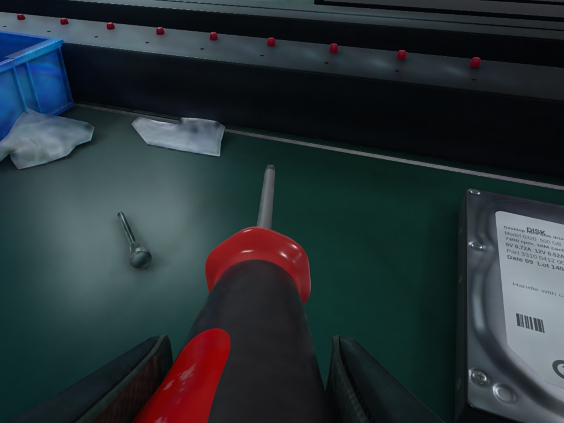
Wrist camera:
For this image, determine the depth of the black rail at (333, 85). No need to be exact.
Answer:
31 centimetres
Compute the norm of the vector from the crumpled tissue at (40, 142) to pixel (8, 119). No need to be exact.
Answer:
4 centimetres
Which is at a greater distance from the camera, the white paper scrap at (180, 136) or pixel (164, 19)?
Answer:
Pixel (164, 19)
